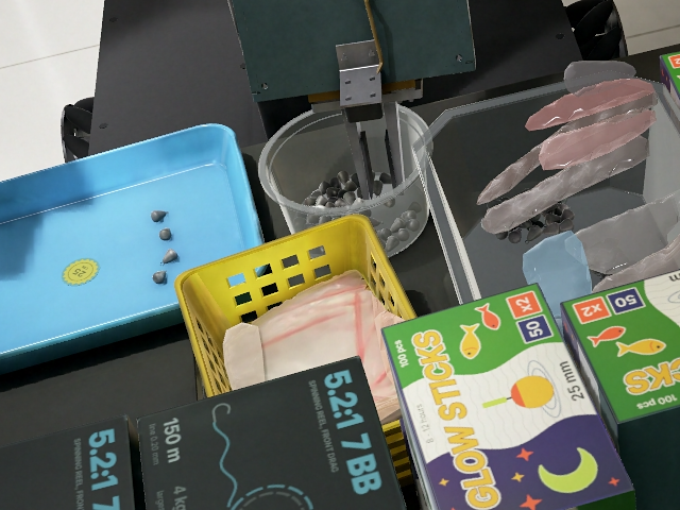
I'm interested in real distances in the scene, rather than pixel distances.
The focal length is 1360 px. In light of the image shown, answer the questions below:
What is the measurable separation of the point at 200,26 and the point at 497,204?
80.1 centimetres

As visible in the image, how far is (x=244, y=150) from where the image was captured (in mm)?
1060

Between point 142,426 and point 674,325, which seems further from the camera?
point 142,426

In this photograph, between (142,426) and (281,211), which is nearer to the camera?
(142,426)

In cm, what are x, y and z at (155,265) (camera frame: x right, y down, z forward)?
(-13.2, 0.7, 97.6)

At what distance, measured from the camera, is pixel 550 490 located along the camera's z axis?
55.2 centimetres

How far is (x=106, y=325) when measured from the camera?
900mm

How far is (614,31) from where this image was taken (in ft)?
5.438

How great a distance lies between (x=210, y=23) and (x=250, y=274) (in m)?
0.833

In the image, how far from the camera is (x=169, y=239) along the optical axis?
99.4cm

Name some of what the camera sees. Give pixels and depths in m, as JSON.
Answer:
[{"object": "yellow basket", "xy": [339, 241], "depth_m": 0.870}, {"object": "colorful box", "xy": [456, 391], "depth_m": 0.599}]

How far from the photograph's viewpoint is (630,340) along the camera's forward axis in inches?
23.93

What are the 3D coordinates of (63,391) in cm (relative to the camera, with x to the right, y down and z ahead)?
(-18.4, 9.1, 90.6)

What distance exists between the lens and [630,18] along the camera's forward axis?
76.79 inches

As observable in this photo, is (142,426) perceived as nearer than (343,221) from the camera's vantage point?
Yes

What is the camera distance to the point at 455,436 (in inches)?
22.90

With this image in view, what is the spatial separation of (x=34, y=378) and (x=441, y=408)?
16.17 inches

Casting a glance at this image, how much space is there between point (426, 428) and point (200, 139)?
50.5cm
